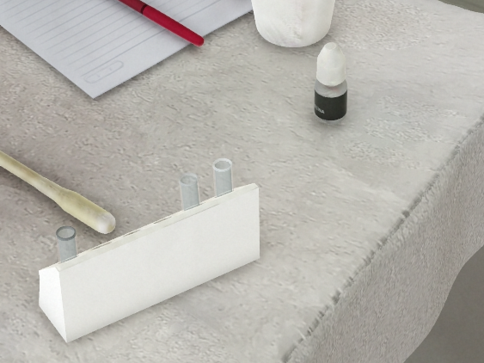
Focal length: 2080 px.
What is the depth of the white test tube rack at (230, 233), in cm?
126.2
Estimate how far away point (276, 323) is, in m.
1.253
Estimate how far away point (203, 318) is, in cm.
125.7
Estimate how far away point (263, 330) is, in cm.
125.0
